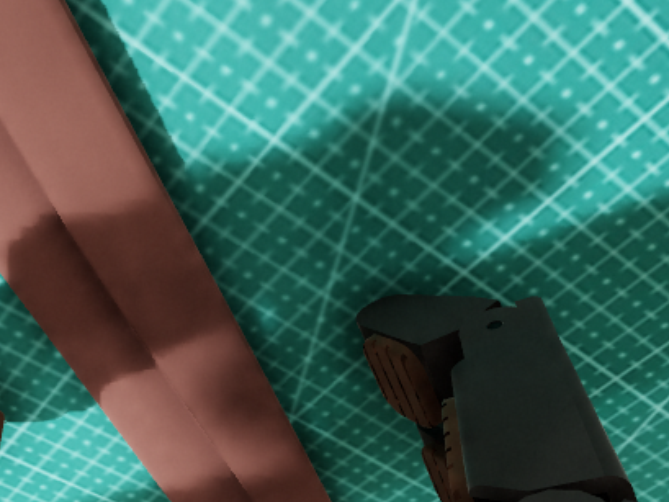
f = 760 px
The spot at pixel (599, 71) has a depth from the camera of 0.141 m.
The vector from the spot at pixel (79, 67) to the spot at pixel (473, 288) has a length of 0.089 m.
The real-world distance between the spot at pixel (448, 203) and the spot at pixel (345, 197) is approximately 0.019 m.
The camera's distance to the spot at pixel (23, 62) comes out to 0.109 m.
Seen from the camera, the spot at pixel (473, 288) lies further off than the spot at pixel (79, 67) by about 0.049 m.
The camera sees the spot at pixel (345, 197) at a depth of 0.144 m.
